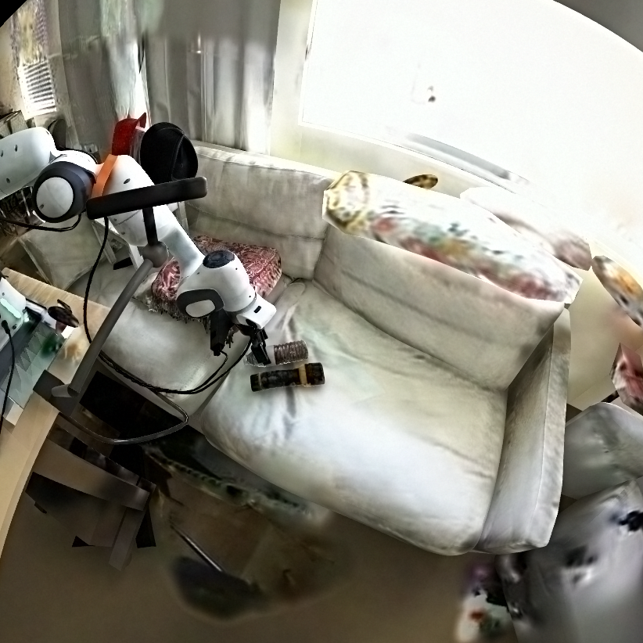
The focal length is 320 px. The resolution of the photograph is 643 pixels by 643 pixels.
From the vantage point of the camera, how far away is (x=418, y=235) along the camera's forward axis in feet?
2.486

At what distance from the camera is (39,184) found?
1.096 ft

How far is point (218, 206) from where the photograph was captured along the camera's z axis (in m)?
1.157

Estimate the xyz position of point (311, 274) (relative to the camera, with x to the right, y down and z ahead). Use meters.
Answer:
(-0.038, -0.175, 1.202)

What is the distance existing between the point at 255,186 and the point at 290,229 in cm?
20.6

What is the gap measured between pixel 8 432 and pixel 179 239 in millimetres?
580

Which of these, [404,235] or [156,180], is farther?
[156,180]

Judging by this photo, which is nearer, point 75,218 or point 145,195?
point 145,195

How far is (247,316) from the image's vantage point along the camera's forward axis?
2.402 ft

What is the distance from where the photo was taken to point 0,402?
41.0cm

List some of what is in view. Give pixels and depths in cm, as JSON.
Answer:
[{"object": "floral blanket", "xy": [461, 248], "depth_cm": 72.6}, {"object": "red hat", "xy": [120, 145], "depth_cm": 88.7}]

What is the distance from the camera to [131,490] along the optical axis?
33.18 inches

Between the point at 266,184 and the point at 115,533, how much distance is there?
1.390 metres

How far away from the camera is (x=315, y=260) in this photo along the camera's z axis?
1154mm

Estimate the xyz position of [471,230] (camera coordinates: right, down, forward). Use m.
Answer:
(0.380, -0.240, 0.740)

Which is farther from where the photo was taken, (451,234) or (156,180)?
(156,180)

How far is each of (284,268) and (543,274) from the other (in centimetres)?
89.8

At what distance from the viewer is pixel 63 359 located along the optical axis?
528 mm
